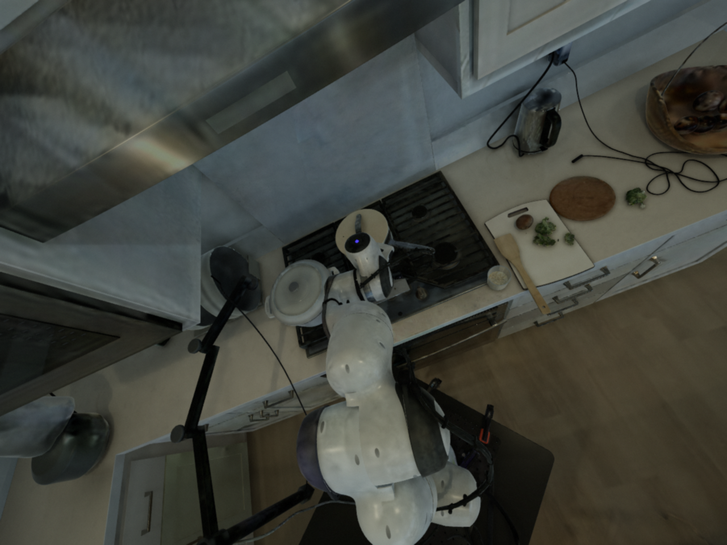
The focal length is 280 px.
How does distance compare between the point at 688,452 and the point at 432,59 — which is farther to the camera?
the point at 688,452

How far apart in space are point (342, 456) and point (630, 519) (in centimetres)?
174.9

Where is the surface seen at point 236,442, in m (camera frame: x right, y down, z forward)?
(-0.821, 1.100, 1.813)

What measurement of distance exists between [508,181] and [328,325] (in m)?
0.947

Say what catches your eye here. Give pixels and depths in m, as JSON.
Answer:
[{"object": "door", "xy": [679, 259], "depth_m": 1.276}, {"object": "hob grate", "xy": [305, 238], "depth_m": 1.258}, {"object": "steel electric kettle", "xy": [541, 131], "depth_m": 1.008}, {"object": "dark rounded container", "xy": [76, 437], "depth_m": 1.105}, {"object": "wooden spatula", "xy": [504, 243], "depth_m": 0.975}]

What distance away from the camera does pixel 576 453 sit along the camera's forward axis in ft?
4.593

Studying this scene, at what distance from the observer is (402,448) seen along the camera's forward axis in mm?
344

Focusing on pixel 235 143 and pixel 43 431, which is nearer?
pixel 235 143

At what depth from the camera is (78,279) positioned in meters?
0.456

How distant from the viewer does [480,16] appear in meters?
0.516

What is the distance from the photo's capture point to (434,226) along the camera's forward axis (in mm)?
1111

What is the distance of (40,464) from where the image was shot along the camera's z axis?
1.087 meters

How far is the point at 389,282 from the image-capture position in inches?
27.57

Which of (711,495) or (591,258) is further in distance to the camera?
(711,495)

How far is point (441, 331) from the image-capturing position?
3.478 feet

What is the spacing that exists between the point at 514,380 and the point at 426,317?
3.338ft

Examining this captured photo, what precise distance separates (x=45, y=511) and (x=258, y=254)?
1386mm

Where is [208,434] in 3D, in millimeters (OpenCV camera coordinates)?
(-836, 873, 1515)
